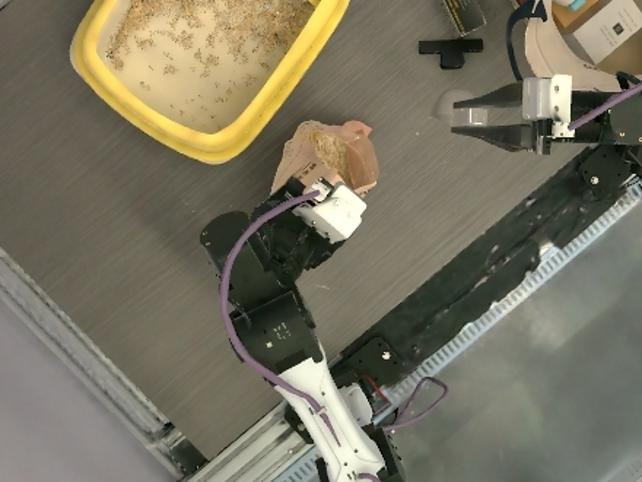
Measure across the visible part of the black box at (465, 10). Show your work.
Real size: about 5.7 cm
Endpoints: (446, 20), (479, 4)
Apparent size = sqrt((479 - 446)^2 + (20 - 4)^2) = 37 px
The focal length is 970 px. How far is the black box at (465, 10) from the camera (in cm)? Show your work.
Depth = focal length * real size / apparent size = 970 * 5.7 / 37 = 149.4 cm
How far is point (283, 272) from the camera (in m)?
1.072
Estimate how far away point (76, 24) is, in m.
1.405
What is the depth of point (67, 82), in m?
1.416
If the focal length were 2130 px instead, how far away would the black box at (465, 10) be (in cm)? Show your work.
Depth = focal length * real size / apparent size = 2130 * 5.7 / 37 = 328.1 cm
